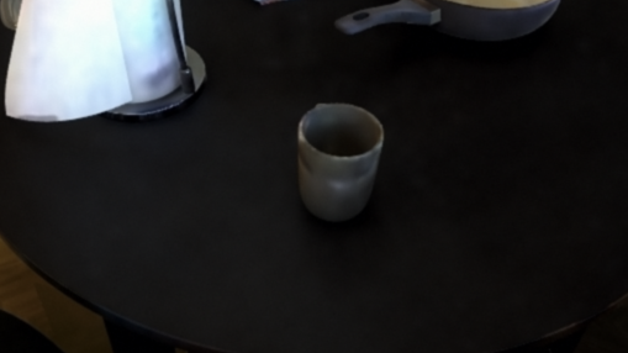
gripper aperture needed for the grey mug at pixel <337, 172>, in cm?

8.2 centimetres

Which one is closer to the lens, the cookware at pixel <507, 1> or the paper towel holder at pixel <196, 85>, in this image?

the paper towel holder

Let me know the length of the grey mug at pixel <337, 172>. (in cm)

12.5 centimetres

